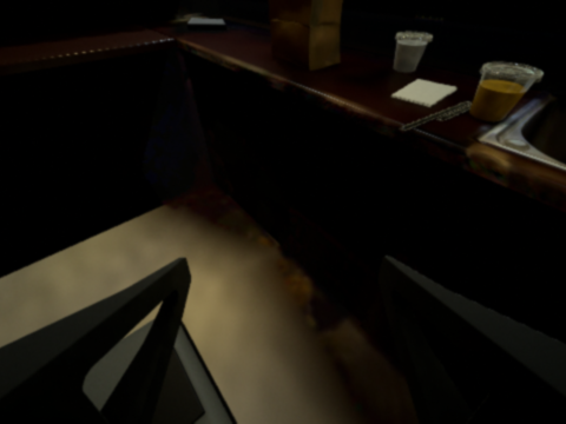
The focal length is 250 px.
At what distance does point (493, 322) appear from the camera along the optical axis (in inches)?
2.51

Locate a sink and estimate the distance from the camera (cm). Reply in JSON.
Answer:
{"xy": [557, 114], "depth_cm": 59.7}

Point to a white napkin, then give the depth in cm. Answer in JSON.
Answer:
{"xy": [425, 97], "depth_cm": 55.2}

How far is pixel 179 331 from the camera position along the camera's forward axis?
787 millimetres

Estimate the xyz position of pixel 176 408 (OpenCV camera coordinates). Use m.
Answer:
(-0.270, 0.496, 0.632)

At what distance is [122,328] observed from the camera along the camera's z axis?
0.07 m

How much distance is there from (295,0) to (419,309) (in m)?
0.81

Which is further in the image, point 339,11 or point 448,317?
point 339,11

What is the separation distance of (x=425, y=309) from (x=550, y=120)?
0.82 m

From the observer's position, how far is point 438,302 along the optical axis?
75mm

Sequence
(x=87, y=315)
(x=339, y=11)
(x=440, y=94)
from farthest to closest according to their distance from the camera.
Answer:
(x=339, y=11)
(x=440, y=94)
(x=87, y=315)

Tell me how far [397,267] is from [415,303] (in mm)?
15

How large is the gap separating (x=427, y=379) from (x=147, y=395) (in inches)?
3.80

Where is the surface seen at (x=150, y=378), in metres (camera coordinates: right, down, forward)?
(-0.047, 0.059, 0.089)

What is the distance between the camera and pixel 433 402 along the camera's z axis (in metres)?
0.08

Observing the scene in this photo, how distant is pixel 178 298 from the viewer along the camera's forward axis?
0.351ft

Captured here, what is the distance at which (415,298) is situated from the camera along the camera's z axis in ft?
0.29

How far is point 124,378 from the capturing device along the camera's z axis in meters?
0.09

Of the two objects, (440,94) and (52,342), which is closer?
(52,342)
